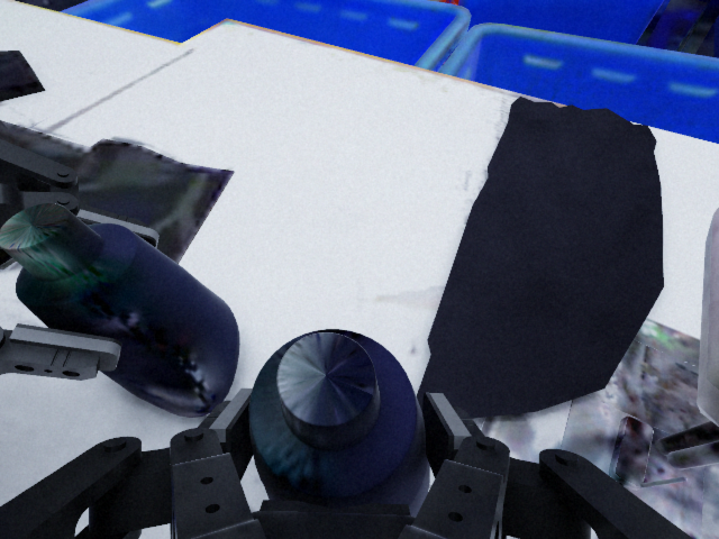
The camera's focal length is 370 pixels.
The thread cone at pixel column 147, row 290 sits 6.2 in from the camera.
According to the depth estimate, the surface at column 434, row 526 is 2.5 in from the camera.
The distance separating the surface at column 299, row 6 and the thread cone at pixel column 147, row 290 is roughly 51.3 in.
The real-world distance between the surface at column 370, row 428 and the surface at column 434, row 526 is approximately 1.8 in.
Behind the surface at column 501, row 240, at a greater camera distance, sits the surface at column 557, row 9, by 41.9 in.
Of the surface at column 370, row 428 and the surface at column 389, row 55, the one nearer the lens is the surface at column 370, row 428.
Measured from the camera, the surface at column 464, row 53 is 33.1 in away.
